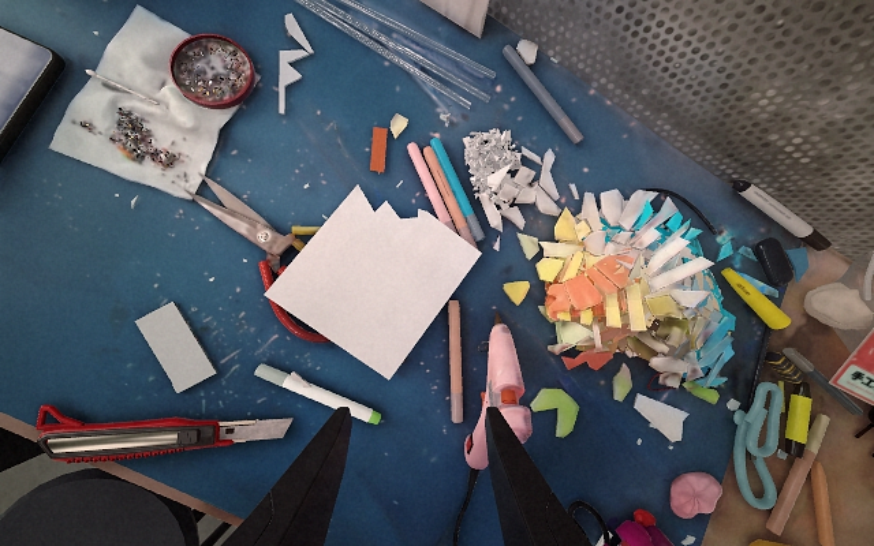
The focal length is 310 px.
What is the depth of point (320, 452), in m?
0.097
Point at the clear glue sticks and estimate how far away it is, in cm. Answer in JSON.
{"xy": [425, 42], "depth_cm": 35.0}
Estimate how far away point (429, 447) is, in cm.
31.5
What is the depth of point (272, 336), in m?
0.301
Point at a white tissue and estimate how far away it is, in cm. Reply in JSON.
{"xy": [171, 144], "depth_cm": 29.9}
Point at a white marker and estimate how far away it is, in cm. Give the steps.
Position in the image: (306, 388)
Edge pixels: (258, 367), (380, 417)
Size in pixels = √((380 − 258)² + (417 − 367)²) = 132 px
Actual size ≈ 12.3 cm
Distance from the camera = focal length × actual size / size in pixels = 310 × 12.3 / 132 = 28.9 cm
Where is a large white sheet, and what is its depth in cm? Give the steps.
Position in the image: (388, 281)
Edge pixels: (316, 232), (434, 317)
Size in pixels = √((434 − 316)² + (317 − 232)²) = 145 px
Actual size ≈ 13.7 cm
Distance from the camera = focal length × actual size / size in pixels = 310 × 13.7 / 145 = 29.3 cm
